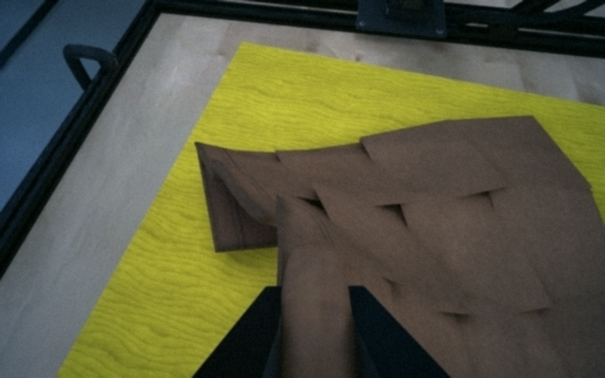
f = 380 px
1. depth check: the point at column 51, row 313 beyond the point at column 499, row 187?
Yes.
2. Tell me if the point at column 599, row 114 is beyond 20 cm from the camera.
Yes.
3. distance from the point at column 71, row 162 to the point at column 599, row 114?
I get 54.3 cm.
4. What's the camera depth reading for the point at column 191, row 271?
About 25.9 cm.
5. I want to know how far the point at column 499, row 187 is from the point at column 332, row 165.
Around 11.5 cm, point to point.
6. Need the closer of the point at column 71, row 162 and the point at column 332, row 165 to the camera.
The point at column 332, row 165 is in front.
7. What's the depth of the point at column 355, row 179 in this frame?
I'd estimate 25.9 cm.
